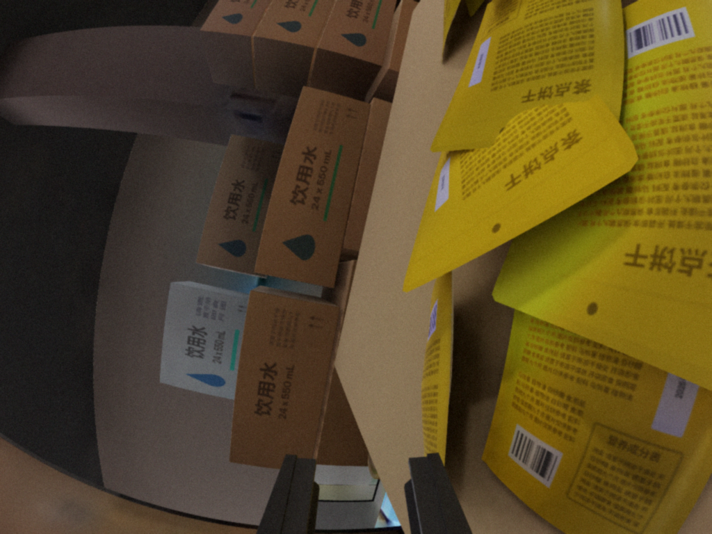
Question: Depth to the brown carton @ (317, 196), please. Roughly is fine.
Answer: 82 centimeters

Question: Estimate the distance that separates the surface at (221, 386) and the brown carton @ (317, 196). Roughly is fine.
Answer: 92 centimeters

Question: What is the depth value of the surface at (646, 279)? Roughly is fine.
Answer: 8 centimeters

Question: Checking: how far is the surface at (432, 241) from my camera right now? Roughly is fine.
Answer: 20 centimeters

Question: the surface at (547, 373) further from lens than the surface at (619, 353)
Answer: yes

